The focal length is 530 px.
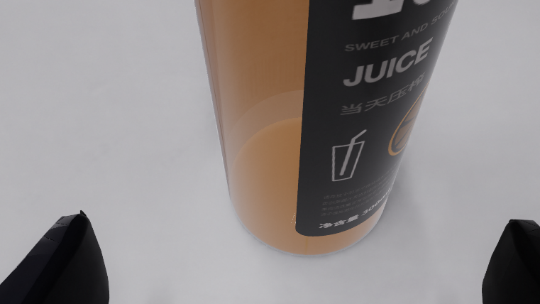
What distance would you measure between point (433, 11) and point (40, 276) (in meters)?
0.076

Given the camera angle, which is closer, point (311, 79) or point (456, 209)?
point (311, 79)

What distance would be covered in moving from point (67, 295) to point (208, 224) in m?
0.083

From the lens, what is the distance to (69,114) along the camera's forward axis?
0.196 m

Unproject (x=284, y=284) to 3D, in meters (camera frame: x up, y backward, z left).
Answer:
(-0.040, -0.160, -0.005)

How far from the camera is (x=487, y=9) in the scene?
222mm

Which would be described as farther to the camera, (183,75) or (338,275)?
(183,75)

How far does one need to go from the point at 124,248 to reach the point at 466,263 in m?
0.106

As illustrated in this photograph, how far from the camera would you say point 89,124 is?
194 mm

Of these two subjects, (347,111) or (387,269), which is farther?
(387,269)

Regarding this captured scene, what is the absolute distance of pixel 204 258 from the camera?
16.5 centimetres

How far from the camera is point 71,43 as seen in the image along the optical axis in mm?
215

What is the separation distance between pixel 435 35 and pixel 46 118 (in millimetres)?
150

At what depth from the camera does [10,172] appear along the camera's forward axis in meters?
0.184

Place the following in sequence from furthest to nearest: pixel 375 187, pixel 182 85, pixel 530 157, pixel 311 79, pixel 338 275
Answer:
pixel 182 85
pixel 530 157
pixel 338 275
pixel 375 187
pixel 311 79

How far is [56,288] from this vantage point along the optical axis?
8.5cm

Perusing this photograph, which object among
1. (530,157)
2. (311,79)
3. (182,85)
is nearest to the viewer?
(311,79)

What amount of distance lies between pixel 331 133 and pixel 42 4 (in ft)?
0.568

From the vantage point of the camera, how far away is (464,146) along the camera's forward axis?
0.608 feet

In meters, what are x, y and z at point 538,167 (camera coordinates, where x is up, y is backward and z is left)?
(-0.005, -0.180, -0.092)

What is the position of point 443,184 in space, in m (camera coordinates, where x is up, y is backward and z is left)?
(-0.011, -0.177, -0.058)

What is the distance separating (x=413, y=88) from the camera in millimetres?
105

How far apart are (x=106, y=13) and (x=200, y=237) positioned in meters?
0.111
